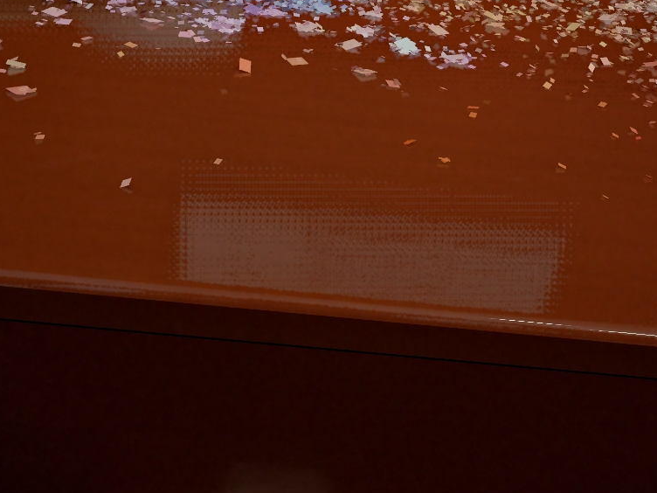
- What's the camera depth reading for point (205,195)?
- 0.086 m
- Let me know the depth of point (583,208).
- 0.092 m
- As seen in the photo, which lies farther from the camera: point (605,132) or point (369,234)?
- point (605,132)
